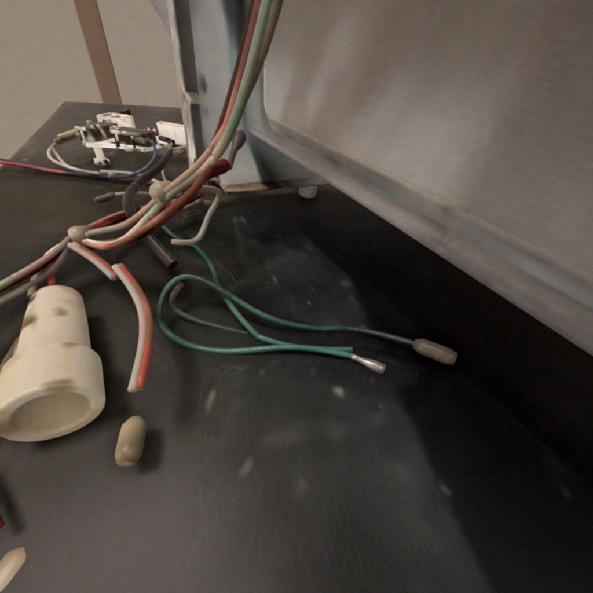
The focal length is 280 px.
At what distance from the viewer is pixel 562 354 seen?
12.0cm

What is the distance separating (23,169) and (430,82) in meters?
0.277

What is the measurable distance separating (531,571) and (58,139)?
0.326 metres

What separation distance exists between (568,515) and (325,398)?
0.232ft

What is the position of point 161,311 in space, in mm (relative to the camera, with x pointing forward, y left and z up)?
(103, 50, -5)

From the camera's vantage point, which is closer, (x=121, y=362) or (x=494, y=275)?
(x=494, y=275)

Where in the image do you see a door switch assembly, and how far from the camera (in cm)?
(95, 136), 21.8 cm

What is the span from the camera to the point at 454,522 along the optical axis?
0.071 meters

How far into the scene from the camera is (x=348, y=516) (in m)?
0.069

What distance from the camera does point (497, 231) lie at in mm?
63

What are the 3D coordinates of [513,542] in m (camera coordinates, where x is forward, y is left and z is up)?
(0.069, -0.054, -0.061)

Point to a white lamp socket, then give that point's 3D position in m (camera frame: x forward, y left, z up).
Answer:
(46,354), at (0.070, 0.063, -0.015)

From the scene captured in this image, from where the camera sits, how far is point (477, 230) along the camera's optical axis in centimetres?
6.8

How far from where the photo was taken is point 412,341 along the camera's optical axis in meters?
0.107

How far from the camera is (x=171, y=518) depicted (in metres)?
0.065

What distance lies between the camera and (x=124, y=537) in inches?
2.44

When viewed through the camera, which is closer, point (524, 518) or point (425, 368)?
point (524, 518)

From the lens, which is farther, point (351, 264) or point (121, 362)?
point (351, 264)
